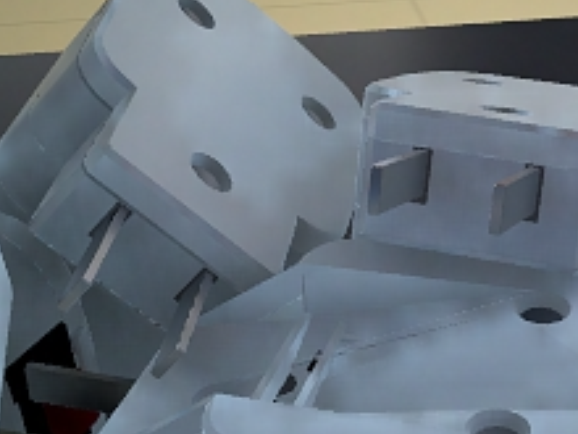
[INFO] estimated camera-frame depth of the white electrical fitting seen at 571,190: 16.0 centimetres
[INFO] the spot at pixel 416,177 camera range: 16.2 centimetres
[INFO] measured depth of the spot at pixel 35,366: 18.2 centimetres
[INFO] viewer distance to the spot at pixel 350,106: 22.7 centimetres
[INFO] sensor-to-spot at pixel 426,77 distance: 20.4 centimetres
